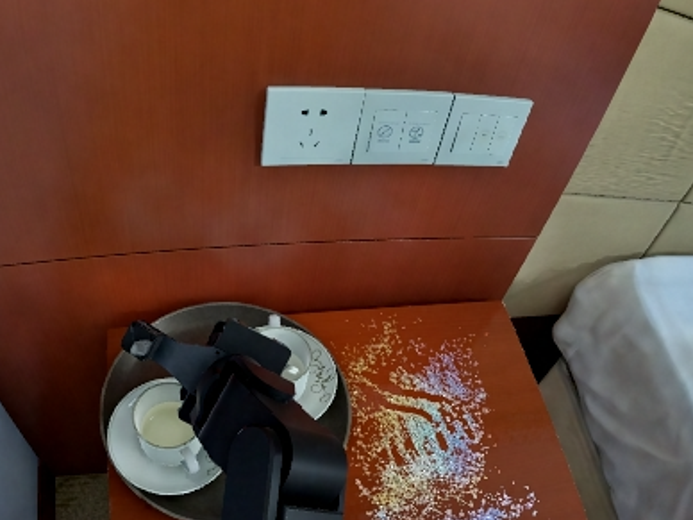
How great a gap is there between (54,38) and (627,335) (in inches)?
33.34

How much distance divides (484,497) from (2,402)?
0.69 metres

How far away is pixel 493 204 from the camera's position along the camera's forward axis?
0.68 metres

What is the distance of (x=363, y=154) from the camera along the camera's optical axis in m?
0.57

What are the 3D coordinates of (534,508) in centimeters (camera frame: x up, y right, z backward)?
(-27.7, 21.8, -60.4)

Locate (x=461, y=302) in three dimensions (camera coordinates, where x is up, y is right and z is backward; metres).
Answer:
(-0.057, 0.158, -0.794)

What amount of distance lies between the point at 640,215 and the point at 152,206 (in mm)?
713

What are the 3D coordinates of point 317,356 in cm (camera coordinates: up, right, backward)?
(-11.1, -3.4, -67.2)

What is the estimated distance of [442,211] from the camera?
66.7cm

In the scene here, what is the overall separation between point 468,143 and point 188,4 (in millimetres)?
303

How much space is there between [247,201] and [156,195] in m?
0.09

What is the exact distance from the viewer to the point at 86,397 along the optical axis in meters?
0.80

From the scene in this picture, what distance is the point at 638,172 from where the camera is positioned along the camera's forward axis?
2.538 feet

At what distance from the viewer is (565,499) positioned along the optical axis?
2.025 ft

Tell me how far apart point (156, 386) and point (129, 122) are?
257 mm

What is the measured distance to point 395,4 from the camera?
0.46 m

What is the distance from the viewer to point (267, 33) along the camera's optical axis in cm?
45.8

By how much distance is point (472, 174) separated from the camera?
2.070 feet
